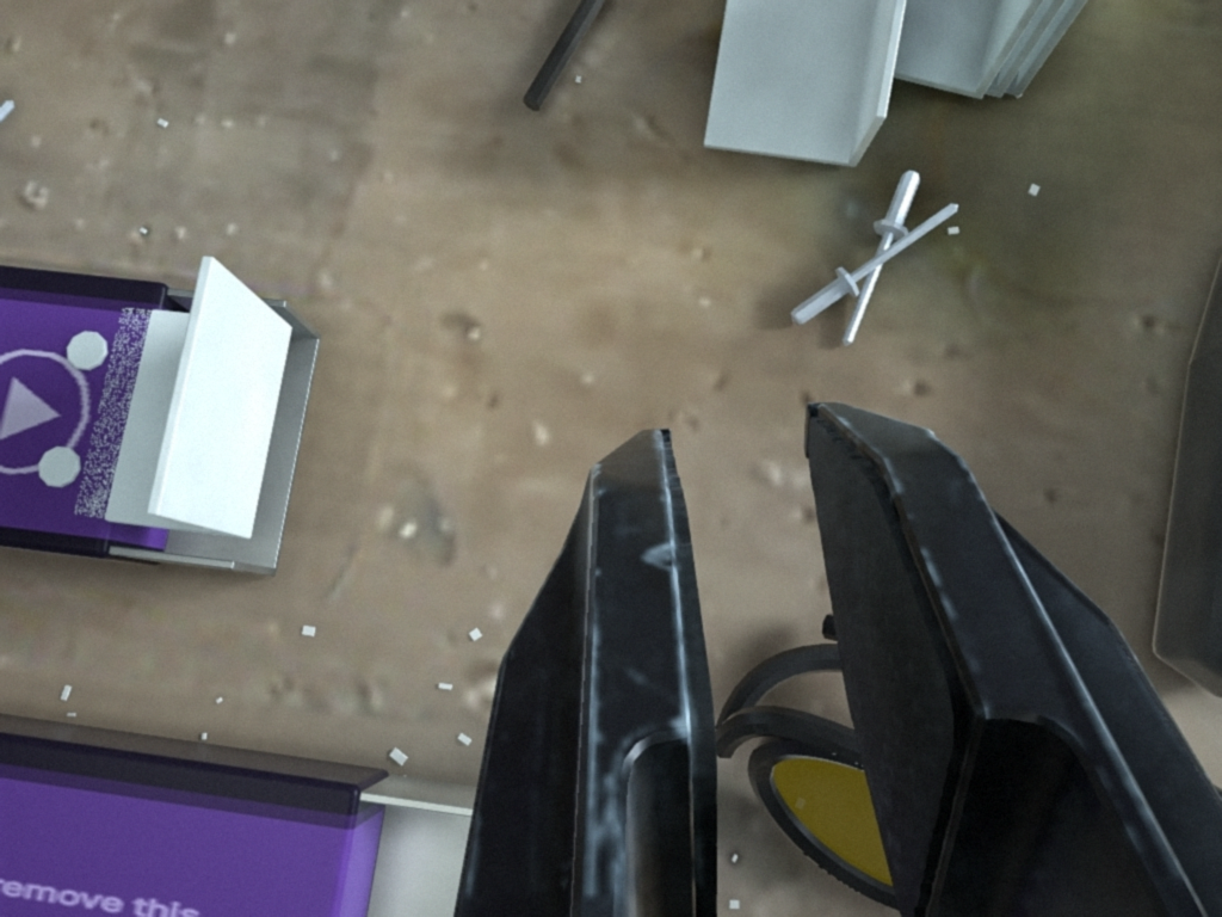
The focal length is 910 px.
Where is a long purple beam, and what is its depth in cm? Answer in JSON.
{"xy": [164, 418], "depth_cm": 17.5}
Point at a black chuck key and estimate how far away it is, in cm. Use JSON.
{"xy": [548, 68], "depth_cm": 20.5}
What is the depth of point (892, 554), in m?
0.067
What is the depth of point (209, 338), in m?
0.148
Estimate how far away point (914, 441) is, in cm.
7.9
